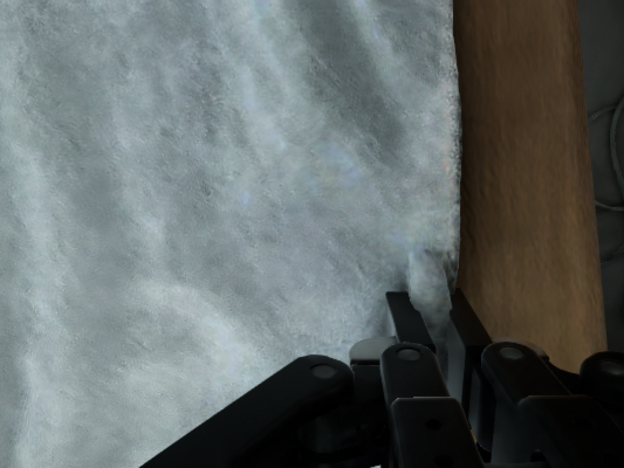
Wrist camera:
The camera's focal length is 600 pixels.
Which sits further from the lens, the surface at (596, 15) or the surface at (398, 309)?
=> The surface at (596, 15) is the farther one.
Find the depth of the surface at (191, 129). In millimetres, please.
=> 150 millimeters.
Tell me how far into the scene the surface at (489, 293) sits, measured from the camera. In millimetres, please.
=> It's 172 millimeters away.
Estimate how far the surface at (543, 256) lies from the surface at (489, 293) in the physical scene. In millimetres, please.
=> About 18 millimeters apart.
